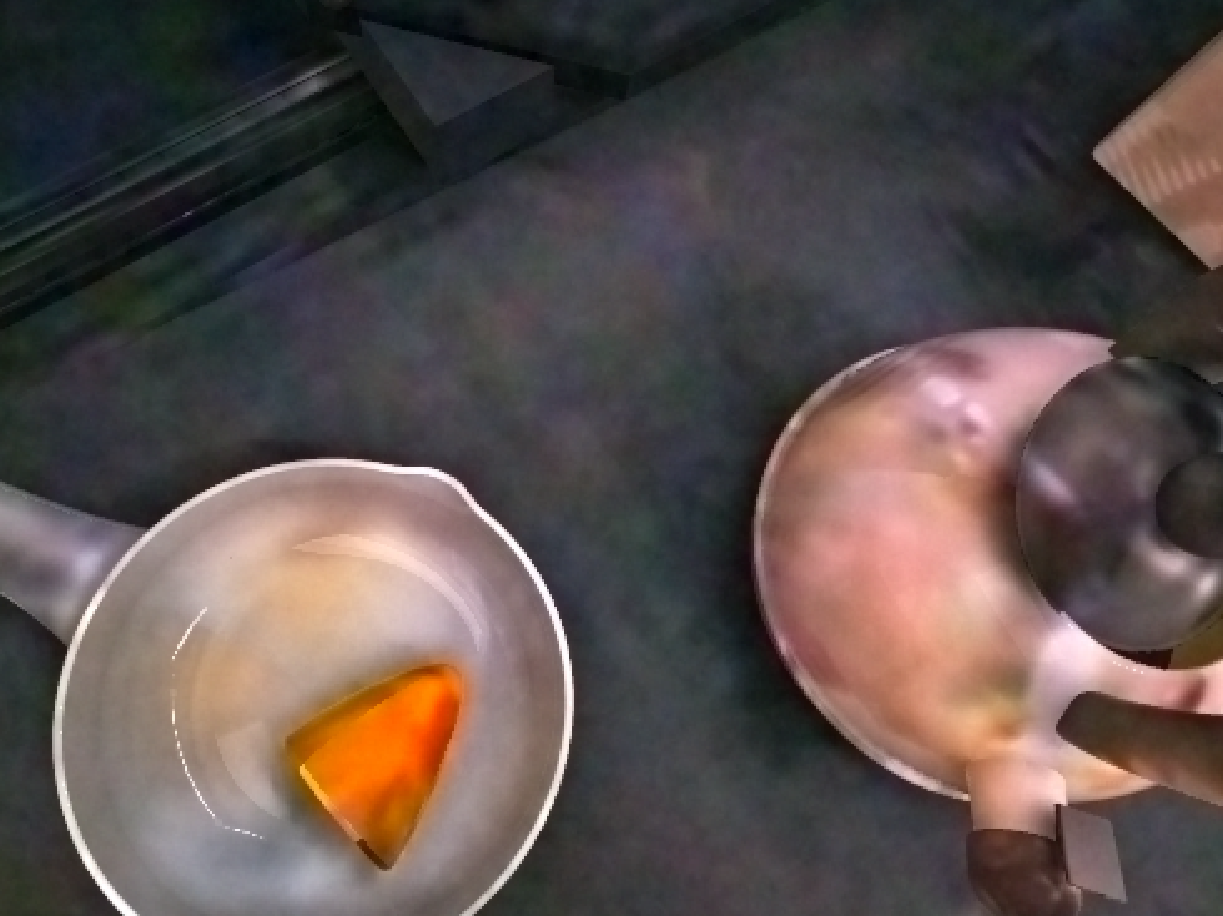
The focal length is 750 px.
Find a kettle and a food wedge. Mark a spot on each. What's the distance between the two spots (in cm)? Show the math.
Kettle: pixel (912, 570), depth: about 15.8 cm
Food wedge: pixel (340, 757), depth: about 16.2 cm
Gap across the image: about 12.8 cm
Depth gap = 16.2 - 15.8 = 0.4 cm
Straight-line distance = sqrt(gap across the image^2 + depth gap^2) = sqrt(12.8^2 + 0.4^2) = 12.8 cm
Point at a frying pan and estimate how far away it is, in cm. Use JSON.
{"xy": [268, 877], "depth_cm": 18.3}
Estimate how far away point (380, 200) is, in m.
0.234
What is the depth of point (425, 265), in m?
0.229
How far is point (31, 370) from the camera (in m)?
0.213
